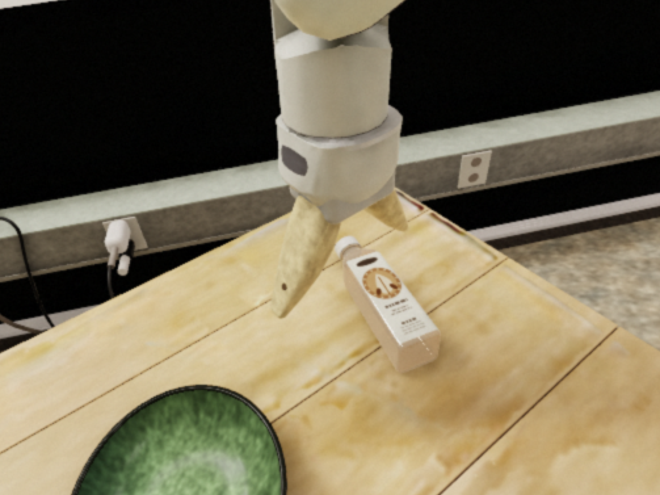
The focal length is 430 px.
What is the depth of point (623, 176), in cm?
125.1
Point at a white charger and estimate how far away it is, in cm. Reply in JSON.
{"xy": [113, 246], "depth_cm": 82.7}
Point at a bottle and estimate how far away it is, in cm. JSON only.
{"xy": [408, 339], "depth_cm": 47.9}
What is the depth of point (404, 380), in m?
0.500
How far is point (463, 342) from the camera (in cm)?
53.1
